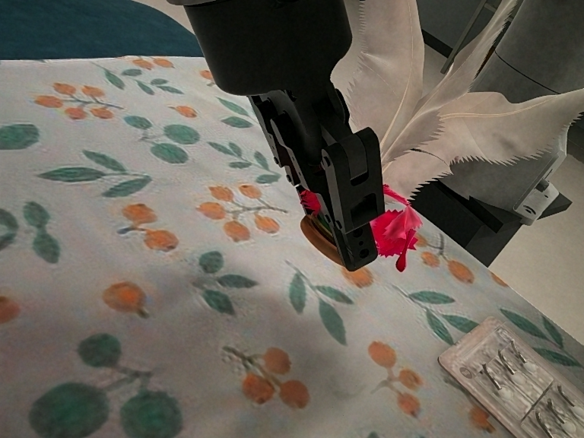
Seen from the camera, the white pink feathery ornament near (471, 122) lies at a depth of 34.1 cm.
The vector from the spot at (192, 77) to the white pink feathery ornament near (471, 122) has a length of 35.8 cm.
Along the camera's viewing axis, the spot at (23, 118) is 43.4 cm out.
